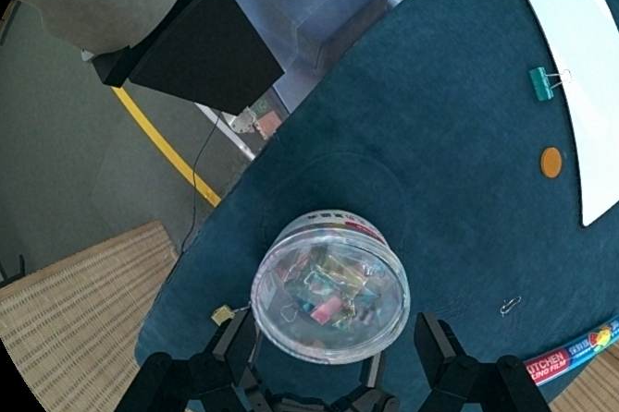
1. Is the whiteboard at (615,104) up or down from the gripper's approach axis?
To aim directly at the whiteboard at (615,104), the end effector must shift, in its own frame, up.
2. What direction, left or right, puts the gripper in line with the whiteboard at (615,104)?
To line up with the whiteboard at (615,104), the gripper must shift right.
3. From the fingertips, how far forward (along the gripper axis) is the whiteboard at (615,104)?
In the gripper's forward direction, the gap from the tips to the whiteboard at (615,104) measures 8.8 cm.
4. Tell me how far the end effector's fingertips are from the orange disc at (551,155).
From the end effector fingertips to the orange disc at (551,155) it is 24.8 cm.
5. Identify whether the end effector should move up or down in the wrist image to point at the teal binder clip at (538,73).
To line up on the teal binder clip at (538,73), the camera view shows the gripper should go up.
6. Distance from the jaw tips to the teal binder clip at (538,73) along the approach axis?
The forward offset of the teal binder clip at (538,73) from the gripper's fingertips along the gripper's axis is 7.9 cm.
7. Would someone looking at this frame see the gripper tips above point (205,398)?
Yes.
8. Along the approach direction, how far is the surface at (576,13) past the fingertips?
Along the gripper's pointing direction, the surface at (576,13) lies ahead of the fingertips by 8.8 cm.
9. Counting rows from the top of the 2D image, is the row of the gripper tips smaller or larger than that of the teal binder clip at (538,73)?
The row number is larger for the gripper tips.
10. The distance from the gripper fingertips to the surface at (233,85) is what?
The separation between the fingertips and the surface at (233,85) measures 40.0 cm.
